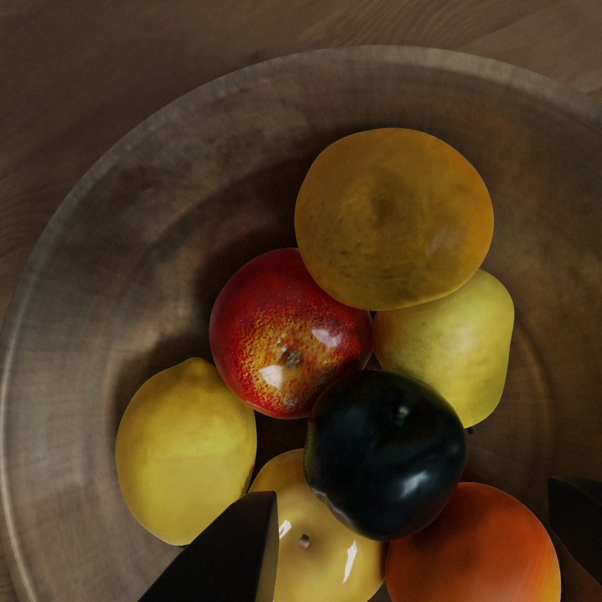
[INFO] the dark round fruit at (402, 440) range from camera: 18.2 cm
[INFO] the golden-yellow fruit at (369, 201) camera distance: 17.9 cm
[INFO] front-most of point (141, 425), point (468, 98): point (468, 98)
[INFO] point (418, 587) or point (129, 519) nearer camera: point (418, 587)
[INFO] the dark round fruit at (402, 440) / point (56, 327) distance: 16.6 cm
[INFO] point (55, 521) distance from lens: 23.9 cm
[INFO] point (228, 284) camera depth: 23.5 cm
